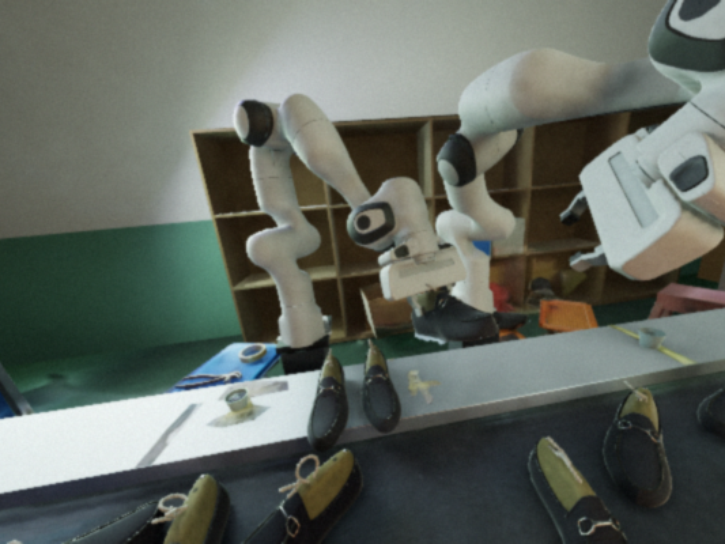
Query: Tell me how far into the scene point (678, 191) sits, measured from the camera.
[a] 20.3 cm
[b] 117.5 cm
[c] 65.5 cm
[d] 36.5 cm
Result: a
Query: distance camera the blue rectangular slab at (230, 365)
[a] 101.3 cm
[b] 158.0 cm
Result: a
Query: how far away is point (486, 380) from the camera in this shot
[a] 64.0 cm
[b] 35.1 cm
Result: a
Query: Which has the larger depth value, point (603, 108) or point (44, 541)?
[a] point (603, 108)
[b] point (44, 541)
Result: b
